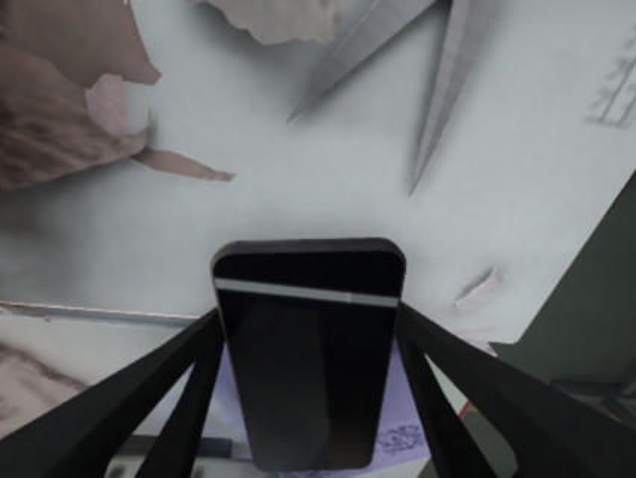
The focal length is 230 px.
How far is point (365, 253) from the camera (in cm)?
8.6
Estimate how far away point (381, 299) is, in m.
0.095
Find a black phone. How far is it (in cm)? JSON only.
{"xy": [296, 417], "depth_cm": 12.7}
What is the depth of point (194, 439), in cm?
7.9
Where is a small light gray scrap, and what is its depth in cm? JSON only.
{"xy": [491, 283], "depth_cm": 12.2}
